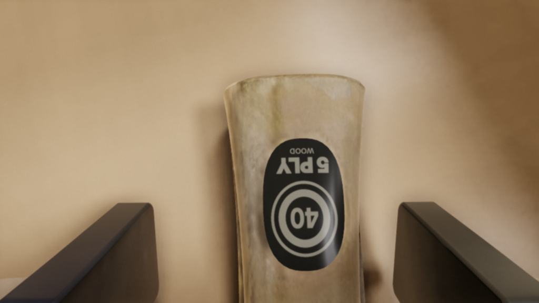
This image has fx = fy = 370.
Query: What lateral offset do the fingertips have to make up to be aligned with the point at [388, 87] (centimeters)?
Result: Best guess: 3.2 cm to the right.
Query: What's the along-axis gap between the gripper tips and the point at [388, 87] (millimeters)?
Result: It's 29 mm.
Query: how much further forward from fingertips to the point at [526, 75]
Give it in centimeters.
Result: 3.1 cm or so.
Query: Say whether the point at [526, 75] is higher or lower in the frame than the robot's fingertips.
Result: In the frame, the point at [526, 75] appears higher than the robot's fingertips.
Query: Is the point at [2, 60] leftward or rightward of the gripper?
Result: The answer is left.
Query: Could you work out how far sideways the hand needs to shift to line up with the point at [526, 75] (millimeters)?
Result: For the point at [526, 75]: 72 mm to the right.
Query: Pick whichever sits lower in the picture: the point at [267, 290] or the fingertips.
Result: In the picture, the point at [267, 290] appears lower than the fingertips.
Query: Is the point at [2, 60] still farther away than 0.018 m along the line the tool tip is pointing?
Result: yes
